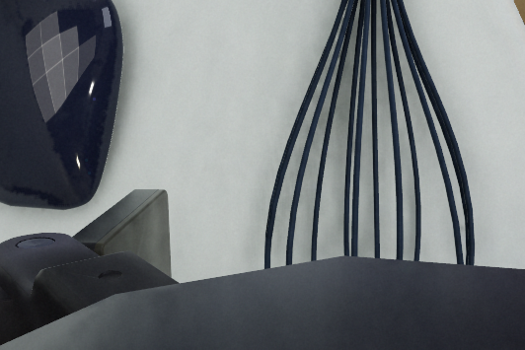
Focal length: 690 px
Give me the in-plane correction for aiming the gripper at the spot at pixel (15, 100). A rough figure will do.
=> Correction is 4 inches left and 1 inch up.
